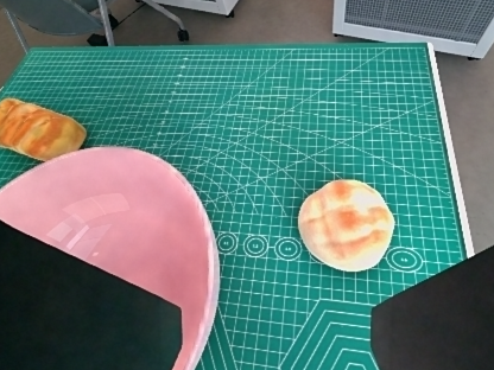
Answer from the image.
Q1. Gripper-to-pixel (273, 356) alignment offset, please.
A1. 0.4cm to the left, 13.2cm down.

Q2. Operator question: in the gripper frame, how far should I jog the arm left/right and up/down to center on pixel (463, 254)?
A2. 16.1cm to the right, 6.0cm down.

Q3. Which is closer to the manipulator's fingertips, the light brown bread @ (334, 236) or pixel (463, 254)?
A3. The light brown bread @ (334, 236).

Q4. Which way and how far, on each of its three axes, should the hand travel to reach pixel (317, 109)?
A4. 4.5cm to the right, 6.8cm up, 26.9cm forward.

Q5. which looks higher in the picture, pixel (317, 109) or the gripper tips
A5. Pixel (317, 109).

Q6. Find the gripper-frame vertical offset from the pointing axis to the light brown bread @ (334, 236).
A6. 3.6cm down.

